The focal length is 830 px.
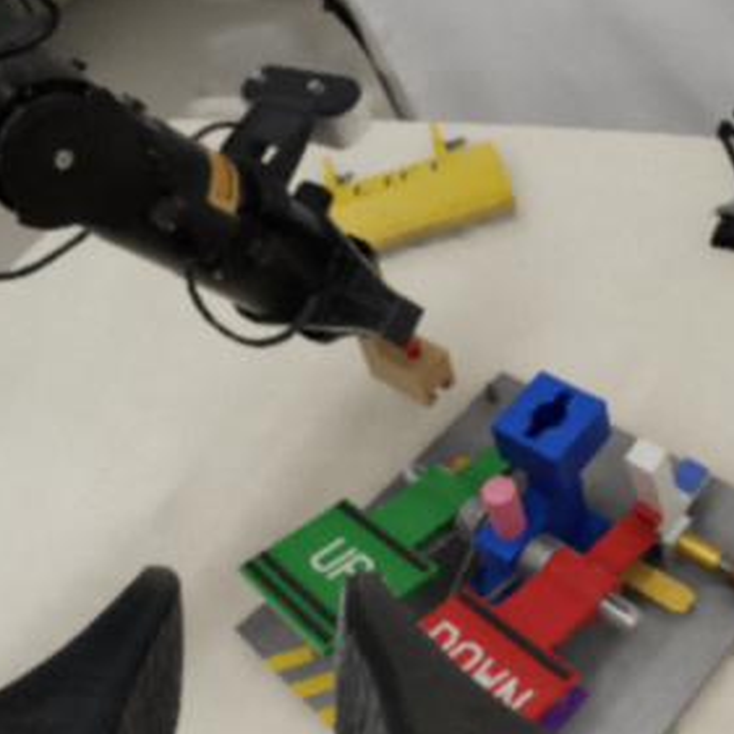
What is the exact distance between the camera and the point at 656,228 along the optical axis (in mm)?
556

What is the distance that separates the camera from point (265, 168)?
0.352 meters

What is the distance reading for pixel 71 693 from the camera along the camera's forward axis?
0.076m

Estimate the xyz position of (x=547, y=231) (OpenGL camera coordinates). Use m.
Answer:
(0.133, 0.097, -0.592)

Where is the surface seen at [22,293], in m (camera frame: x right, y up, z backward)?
(-0.344, 0.070, -0.775)

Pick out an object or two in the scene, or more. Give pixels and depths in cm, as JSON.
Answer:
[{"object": "pillar", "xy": [560, 437], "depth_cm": 33.6}, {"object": "yellow angled plate", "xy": [395, 212], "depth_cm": 63.7}, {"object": "pawl", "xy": [654, 500], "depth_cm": 34.6}]

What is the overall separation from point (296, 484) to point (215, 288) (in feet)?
0.571

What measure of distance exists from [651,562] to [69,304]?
0.563 m

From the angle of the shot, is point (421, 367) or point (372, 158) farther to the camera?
point (372, 158)

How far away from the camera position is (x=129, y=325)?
2.219ft

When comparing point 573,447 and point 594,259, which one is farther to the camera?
point 594,259

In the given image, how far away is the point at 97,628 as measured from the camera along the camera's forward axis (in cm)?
9.3

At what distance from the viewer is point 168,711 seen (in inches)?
4.08

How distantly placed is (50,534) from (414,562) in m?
0.293

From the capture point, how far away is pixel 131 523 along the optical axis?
0.518m

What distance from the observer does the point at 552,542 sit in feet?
1.170

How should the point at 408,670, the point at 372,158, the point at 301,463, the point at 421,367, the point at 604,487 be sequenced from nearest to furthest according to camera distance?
the point at 408,670, the point at 604,487, the point at 421,367, the point at 301,463, the point at 372,158

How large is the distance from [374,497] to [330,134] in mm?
213
